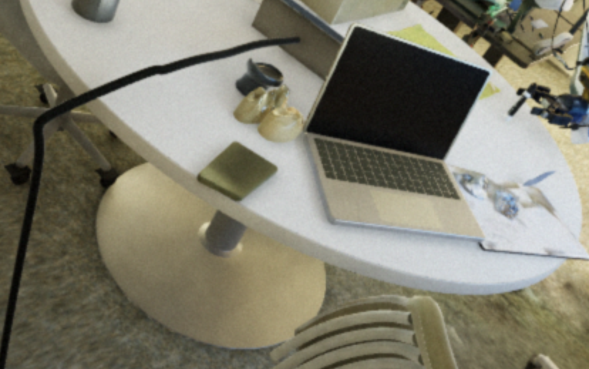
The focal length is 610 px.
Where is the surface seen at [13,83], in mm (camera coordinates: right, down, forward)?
(-886, -319, 1917)

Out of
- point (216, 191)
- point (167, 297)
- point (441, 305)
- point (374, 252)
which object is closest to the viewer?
point (216, 191)

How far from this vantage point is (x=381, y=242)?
3.086ft

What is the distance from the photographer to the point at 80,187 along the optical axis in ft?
5.676

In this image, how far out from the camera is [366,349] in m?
0.738

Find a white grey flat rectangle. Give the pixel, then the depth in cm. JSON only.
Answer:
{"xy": [508, 220], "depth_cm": 116.5}

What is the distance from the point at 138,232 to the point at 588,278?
201.4 cm

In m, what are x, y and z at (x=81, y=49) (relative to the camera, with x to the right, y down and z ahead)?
(-0.334, -0.213, 0.953)

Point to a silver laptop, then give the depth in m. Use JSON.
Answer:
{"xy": [363, 116], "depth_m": 1.081}

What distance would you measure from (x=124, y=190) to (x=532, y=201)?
1130 mm

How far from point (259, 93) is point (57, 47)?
0.321m

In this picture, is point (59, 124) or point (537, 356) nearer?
point (59, 124)

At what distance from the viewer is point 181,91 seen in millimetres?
991

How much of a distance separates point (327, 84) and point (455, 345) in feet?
4.110

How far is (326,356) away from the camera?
0.799 metres

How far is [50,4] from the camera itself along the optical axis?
3.288 ft

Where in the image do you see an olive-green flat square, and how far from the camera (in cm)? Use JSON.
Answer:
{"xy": [239, 180], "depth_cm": 87.4}

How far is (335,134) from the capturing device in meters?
1.083

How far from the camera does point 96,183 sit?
1.769 metres

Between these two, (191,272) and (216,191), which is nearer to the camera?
(216,191)
